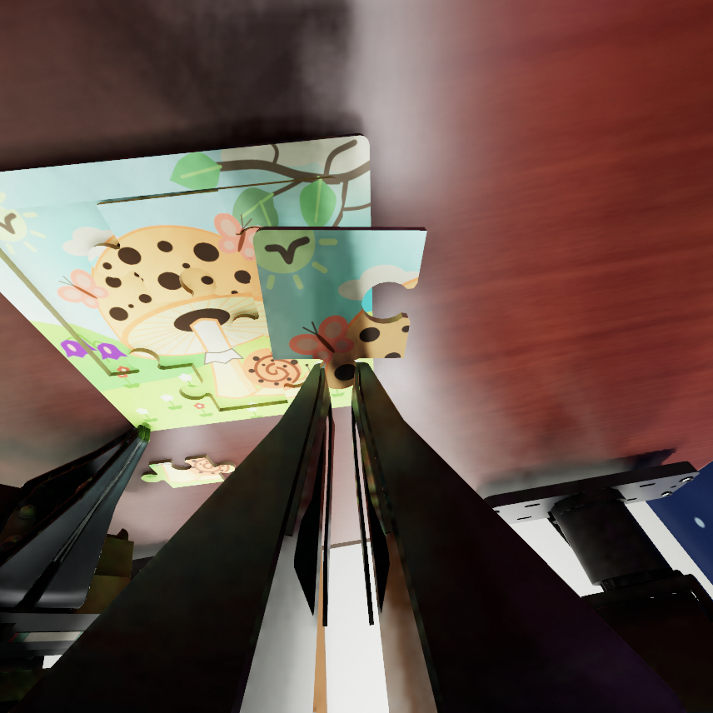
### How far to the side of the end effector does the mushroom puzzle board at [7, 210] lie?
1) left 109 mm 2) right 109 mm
1)

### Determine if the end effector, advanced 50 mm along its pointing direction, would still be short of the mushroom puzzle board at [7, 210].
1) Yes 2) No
2)

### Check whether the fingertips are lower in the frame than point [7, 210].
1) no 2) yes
2)

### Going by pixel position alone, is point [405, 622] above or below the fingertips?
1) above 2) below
2)

